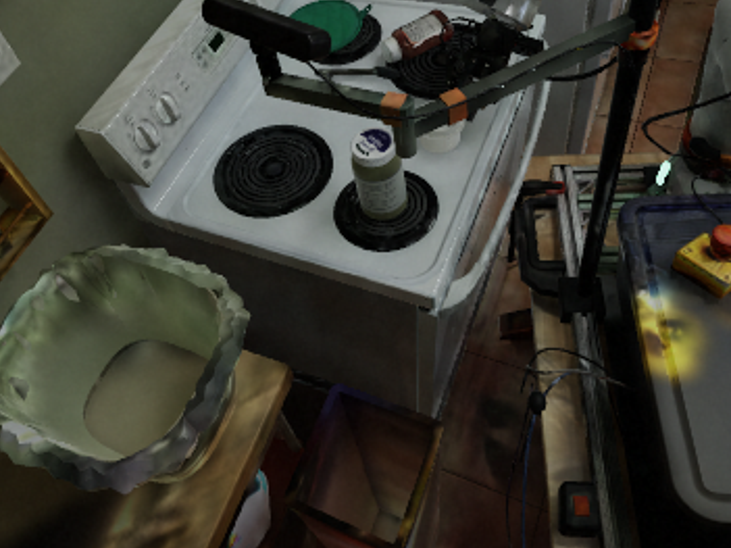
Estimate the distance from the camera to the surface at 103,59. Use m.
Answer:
1.17
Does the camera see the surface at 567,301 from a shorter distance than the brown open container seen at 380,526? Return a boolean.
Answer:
True
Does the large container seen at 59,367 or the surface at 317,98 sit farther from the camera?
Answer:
large container seen at 59,367
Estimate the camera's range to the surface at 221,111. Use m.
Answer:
1.39
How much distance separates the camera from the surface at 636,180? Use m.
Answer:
1.37
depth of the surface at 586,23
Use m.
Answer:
1.70
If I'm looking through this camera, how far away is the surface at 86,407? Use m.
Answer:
1.06
